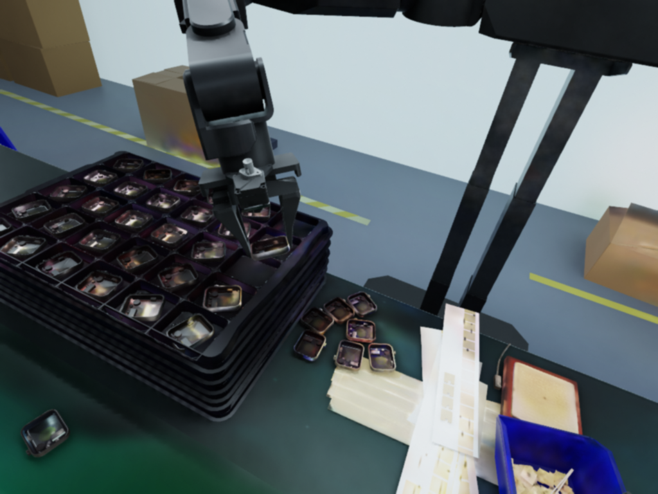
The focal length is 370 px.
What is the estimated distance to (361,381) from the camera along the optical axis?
51.0 centimetres

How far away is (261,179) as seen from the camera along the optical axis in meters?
0.303

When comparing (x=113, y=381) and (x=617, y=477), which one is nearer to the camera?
(x=617, y=477)

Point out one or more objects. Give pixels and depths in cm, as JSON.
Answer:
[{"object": "blue plastic bin", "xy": [599, 471], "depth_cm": 40.4}, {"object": "cream backing strips", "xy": [354, 400], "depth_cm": 48.8}, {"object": "reddish-brown tray", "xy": [508, 375], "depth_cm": 52.7}, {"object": "white card sheet strip", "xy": [454, 361], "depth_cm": 54.4}]

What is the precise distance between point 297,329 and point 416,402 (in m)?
0.200

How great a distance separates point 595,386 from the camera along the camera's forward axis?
0.542 meters

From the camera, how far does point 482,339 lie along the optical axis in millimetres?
590

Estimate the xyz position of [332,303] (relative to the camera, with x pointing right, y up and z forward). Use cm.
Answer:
(0.6, -9.4, 61.5)

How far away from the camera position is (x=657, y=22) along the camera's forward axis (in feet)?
1.469

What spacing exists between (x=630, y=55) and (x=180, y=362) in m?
0.670

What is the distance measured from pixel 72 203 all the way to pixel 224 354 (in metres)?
0.380

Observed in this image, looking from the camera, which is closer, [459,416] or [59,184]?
[459,416]

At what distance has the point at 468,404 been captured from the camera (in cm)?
49.3

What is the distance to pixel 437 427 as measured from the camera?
1.527ft

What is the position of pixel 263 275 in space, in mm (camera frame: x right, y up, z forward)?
(-90, -39, 505)

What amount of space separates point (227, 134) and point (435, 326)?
1.442 ft

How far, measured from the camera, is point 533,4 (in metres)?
0.491

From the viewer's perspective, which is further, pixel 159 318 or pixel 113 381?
pixel 113 381
